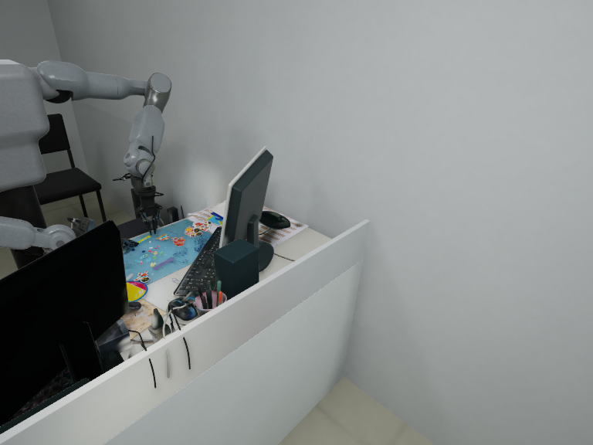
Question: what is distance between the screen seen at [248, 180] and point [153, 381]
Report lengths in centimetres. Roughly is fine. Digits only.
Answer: 60

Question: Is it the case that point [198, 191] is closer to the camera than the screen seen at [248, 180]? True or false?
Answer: False.

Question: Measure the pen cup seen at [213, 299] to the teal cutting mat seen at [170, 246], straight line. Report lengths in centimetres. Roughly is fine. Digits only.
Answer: 45

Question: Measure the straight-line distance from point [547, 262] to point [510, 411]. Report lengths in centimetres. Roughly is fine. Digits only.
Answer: 58

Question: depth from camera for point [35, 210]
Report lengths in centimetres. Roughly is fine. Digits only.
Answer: 130

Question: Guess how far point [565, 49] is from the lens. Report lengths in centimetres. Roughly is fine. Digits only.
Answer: 84

